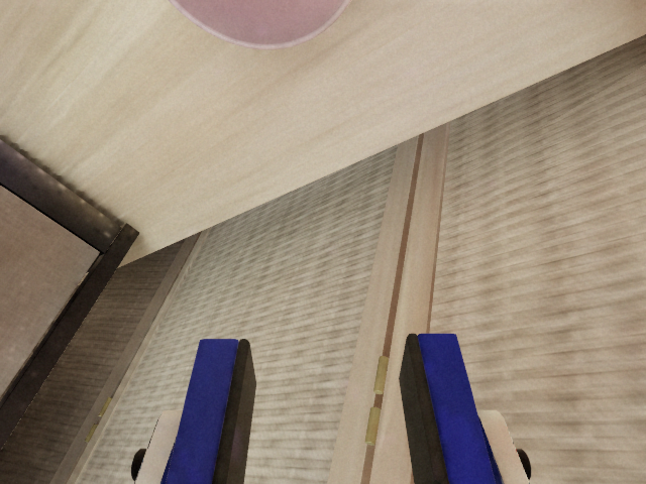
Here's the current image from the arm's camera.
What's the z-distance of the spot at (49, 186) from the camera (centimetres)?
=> The depth is 41.9 centimetres.
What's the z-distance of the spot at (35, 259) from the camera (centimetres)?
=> The depth is 39.3 centimetres.
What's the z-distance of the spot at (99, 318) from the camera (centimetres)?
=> The depth is 62.0 centimetres.
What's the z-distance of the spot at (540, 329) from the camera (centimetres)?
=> The depth is 21.5 centimetres.
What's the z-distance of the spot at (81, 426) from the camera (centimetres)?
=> The depth is 51.2 centimetres.
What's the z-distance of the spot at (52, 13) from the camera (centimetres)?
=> The depth is 29.1 centimetres.
